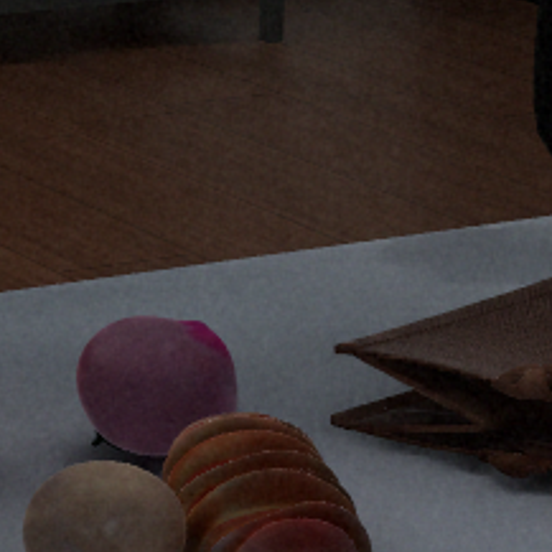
Comparing the spot at (232, 281) and the spot at (398, 517), the smaller distance from the camera belongs to the spot at (398, 517).
In this image, the depth of the pink toy fruit at (153, 380) is roughly one hundred forty-five centimetres.
The camera sees the spot at (400, 250) at a depth of one hundred eighty centimetres.
The z-distance from the camera to the spot at (77, 540) is one hundred twenty-nine centimetres.
The depth gap between the spot at (225, 512) and the farther spot at (359, 245) is forty-eight centimetres.
The distance of the spot at (77, 540) from the spot at (232, 281) is about forty-six centimetres.
